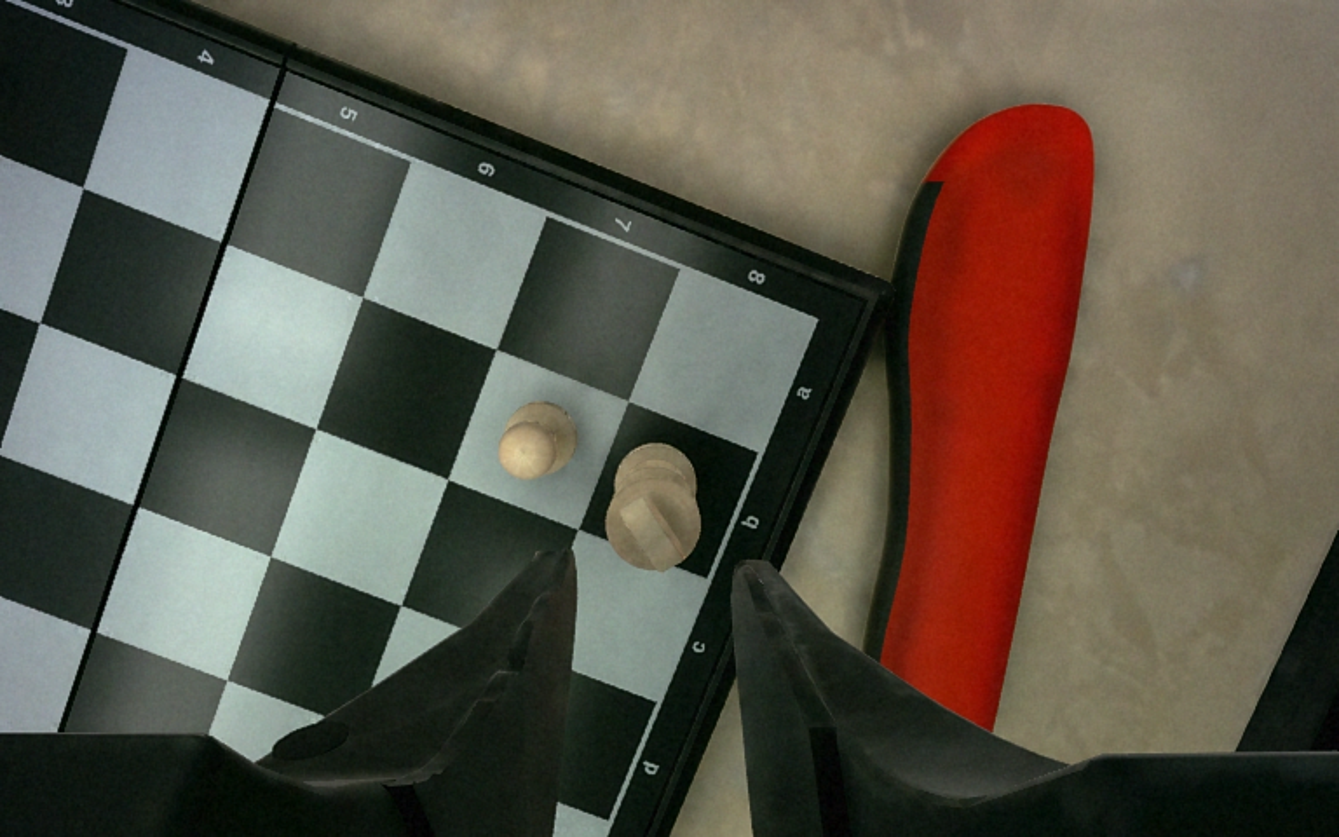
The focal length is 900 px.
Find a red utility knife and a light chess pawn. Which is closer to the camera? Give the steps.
Red utility knife: at (945, 471), depth: about 20.7 cm
Light chess pawn: at (548, 443), depth: about 17.7 cm
Compare the depths: 17.7 < 20.7
Closer to the camera: light chess pawn
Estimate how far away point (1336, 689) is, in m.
0.240
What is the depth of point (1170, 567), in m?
0.225
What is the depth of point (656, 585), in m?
0.207
